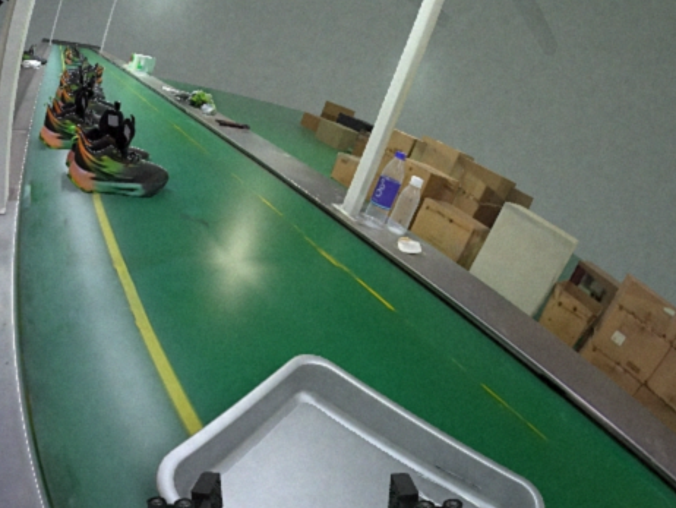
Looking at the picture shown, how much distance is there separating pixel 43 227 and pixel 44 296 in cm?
19.1

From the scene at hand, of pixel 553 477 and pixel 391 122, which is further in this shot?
pixel 391 122

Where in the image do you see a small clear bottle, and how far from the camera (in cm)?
(411, 201), 105.6 cm

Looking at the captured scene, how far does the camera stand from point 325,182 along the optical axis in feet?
4.415

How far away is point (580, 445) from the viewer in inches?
20.16

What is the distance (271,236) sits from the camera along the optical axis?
0.811 meters

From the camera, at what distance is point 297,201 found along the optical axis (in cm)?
110.2

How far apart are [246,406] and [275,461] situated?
69 mm

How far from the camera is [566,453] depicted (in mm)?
486

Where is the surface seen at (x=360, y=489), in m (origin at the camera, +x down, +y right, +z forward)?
(0.246, 0.028, 0.336)

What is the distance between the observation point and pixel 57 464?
22.1 cm

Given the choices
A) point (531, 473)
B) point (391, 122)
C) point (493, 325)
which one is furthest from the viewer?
point (391, 122)

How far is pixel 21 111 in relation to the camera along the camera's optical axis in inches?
34.07

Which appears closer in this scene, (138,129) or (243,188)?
(243,188)

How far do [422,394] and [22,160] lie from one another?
0.925m

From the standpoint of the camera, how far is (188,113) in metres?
1.768

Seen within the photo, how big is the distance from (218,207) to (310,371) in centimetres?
54.6

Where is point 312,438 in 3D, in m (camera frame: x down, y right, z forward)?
(0.204, -0.026, 0.378)
